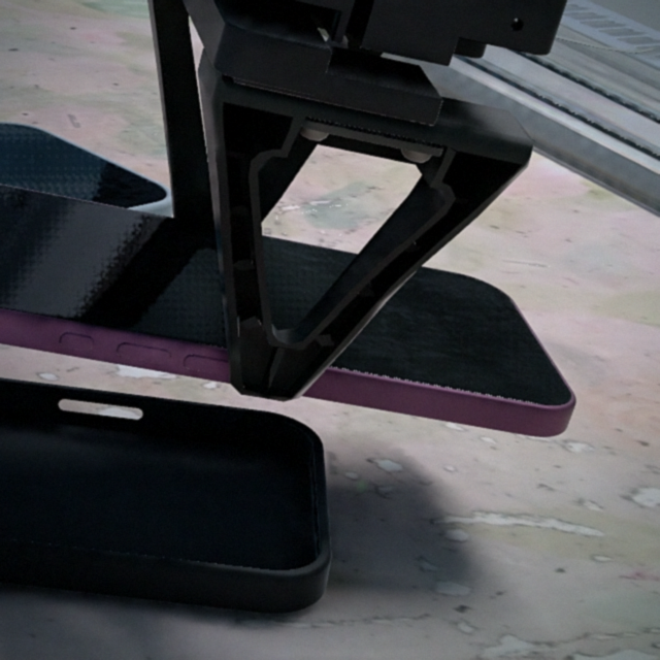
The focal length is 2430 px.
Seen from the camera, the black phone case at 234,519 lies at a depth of fifty-three centimetres.
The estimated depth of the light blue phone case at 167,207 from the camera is sixty-nine centimetres.
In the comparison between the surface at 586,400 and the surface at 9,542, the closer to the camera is the surface at 9,542.
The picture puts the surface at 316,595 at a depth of fifty-one centimetres.
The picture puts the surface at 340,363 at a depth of fifty-one centimetres.
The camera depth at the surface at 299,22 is forty-six centimetres.
